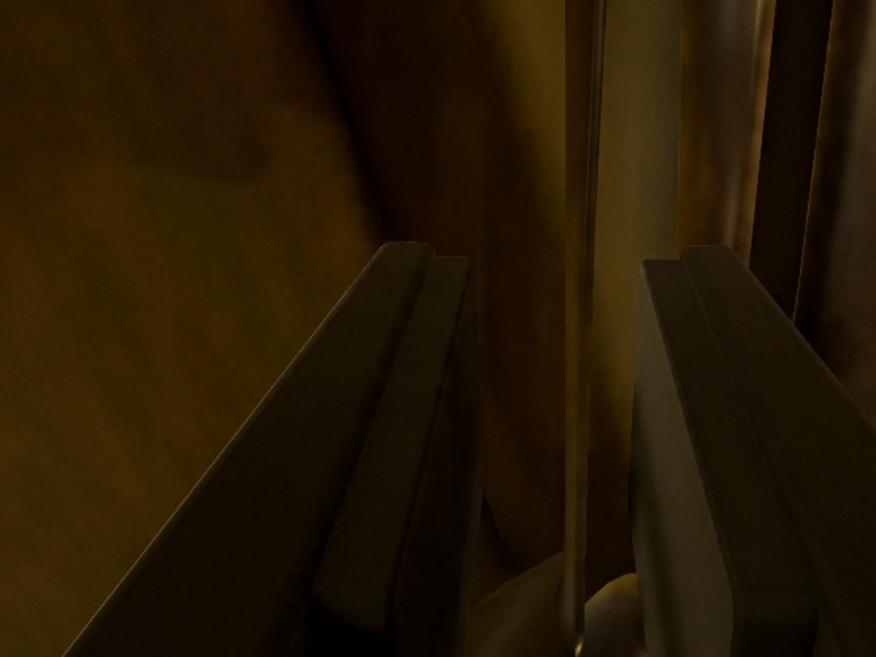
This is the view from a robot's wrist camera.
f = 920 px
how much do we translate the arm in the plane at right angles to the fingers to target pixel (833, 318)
Right by 2.5 cm; up by 0.2 cm
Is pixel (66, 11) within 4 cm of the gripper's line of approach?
No
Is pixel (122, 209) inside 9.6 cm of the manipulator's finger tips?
Yes
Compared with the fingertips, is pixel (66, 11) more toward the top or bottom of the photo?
Top
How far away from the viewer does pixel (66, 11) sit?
10.6 cm
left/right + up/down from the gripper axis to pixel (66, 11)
Left by 5.7 cm; up by 2.5 cm
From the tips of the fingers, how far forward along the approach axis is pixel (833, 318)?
0.9 cm
